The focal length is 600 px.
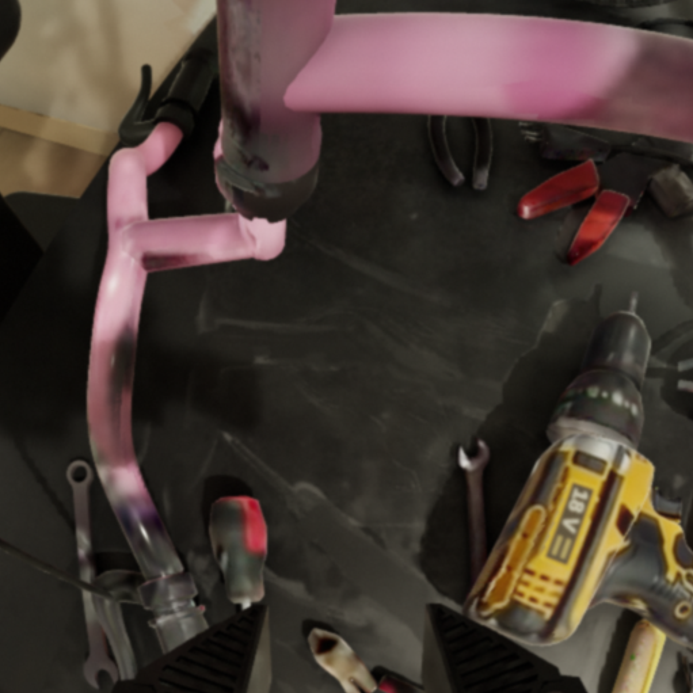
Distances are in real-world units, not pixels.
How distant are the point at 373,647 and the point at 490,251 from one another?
27.0 centimetres

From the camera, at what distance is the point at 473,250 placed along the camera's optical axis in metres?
0.407

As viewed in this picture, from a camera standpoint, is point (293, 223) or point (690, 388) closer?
point (690, 388)

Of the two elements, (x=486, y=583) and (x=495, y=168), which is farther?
(x=495, y=168)

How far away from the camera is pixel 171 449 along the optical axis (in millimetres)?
356

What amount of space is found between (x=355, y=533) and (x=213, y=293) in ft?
0.600

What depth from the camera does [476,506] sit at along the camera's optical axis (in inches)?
13.25

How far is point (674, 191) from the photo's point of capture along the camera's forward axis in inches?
15.90

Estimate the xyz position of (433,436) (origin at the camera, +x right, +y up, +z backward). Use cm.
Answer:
(5.2, -5.5, -35.9)

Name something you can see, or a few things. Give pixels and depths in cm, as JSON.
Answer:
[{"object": "side cutters", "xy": [323, 642], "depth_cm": 30.4}, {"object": "yellow cordless drill", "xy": [574, 533], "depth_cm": 27.6}, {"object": "red handled wire stripper", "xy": [625, 181], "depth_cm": 40.9}]

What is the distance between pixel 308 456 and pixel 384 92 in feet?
0.779

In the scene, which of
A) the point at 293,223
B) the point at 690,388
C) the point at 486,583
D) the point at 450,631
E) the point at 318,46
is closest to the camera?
the point at 450,631

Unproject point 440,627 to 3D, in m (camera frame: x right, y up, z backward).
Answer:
(0.024, -0.075, -0.145)

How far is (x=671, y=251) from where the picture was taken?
0.404 meters

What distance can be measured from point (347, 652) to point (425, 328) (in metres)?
0.206

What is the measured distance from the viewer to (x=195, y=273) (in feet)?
1.320

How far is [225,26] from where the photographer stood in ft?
0.519

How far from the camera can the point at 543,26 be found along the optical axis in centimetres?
15.1
